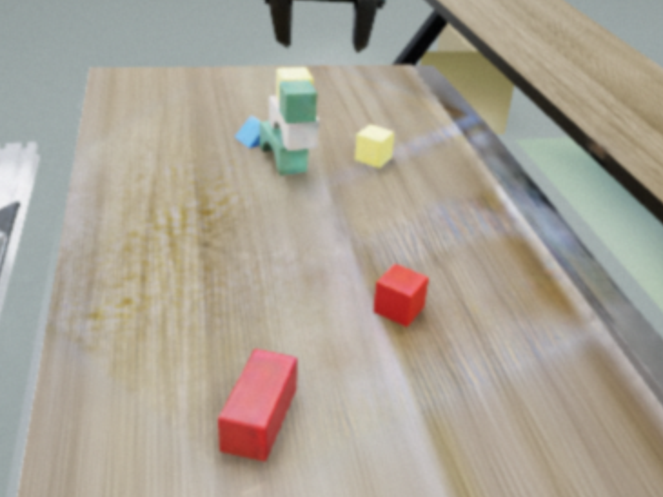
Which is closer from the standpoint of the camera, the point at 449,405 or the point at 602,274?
the point at 449,405

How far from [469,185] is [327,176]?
0.466 ft

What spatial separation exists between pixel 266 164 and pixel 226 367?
28.1 centimetres

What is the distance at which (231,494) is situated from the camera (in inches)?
16.65

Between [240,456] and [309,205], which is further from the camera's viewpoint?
[309,205]

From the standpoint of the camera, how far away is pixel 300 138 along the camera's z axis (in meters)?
0.69

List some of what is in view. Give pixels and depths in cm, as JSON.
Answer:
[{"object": "green arch block", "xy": [289, 160], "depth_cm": 70.5}, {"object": "red cube", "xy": [407, 300], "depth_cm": 52.6}, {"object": "yellow cube", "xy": [375, 153], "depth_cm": 72.6}, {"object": "green cube", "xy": [296, 102], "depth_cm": 66.1}, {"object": "red rectangular block", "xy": [255, 414], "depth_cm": 43.1}]

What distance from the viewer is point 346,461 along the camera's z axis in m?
0.44

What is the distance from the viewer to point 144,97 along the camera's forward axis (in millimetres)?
840

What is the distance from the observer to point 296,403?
0.48m

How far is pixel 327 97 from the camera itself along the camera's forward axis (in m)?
0.87

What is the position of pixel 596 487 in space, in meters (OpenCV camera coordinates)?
(0.160, 0.145, 0.431)

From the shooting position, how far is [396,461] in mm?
443

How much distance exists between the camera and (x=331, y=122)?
0.81 m

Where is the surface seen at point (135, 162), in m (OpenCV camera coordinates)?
(-0.188, -0.084, 0.720)

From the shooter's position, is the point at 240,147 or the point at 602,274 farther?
the point at 240,147

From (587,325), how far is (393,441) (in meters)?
0.20

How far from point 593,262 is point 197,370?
13.31 inches
